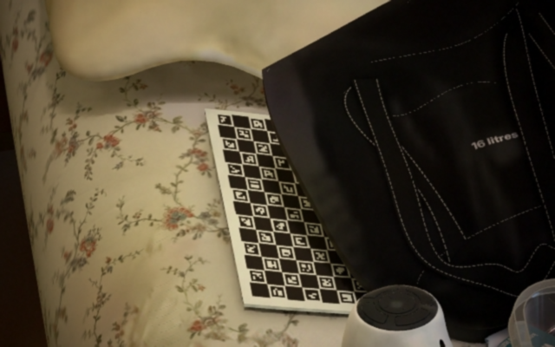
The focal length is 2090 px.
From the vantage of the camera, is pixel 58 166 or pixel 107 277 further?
pixel 58 166

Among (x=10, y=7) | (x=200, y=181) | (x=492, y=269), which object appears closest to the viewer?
(x=492, y=269)

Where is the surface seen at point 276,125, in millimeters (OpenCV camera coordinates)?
(-1, -51, 2227)

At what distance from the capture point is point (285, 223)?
7.762 feet

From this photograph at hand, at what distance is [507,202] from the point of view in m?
2.286

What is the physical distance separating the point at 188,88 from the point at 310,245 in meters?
0.324

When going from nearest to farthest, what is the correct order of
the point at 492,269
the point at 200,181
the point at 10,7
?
the point at 492,269 < the point at 200,181 < the point at 10,7

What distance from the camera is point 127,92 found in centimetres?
256.2

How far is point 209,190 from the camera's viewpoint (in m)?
2.431

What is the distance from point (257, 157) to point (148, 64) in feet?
0.549

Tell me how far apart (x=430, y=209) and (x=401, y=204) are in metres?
0.033

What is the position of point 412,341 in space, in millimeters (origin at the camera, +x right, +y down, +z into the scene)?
(112, 139, 1733)

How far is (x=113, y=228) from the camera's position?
7.933 ft

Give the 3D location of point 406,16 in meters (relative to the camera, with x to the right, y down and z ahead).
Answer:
(0.144, -0.176, 2.333)

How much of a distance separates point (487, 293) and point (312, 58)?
31.8 cm

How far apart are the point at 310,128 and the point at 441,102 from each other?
0.541 ft

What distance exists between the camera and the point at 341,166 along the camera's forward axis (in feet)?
7.404

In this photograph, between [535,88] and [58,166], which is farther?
[58,166]

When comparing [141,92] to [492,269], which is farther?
[141,92]

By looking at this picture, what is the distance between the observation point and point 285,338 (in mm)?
2259

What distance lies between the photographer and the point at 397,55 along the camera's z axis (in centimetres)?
232.7

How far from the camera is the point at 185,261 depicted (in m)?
2.346

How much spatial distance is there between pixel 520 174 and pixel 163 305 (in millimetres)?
420
